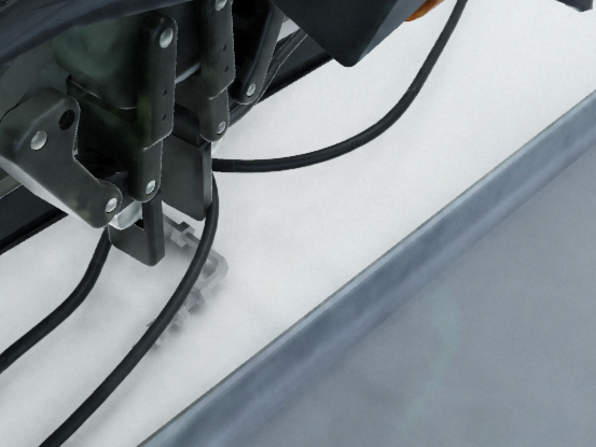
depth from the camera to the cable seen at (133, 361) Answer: 29.6 cm
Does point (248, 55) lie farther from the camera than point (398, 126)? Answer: No
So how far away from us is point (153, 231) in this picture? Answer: 30.9 cm
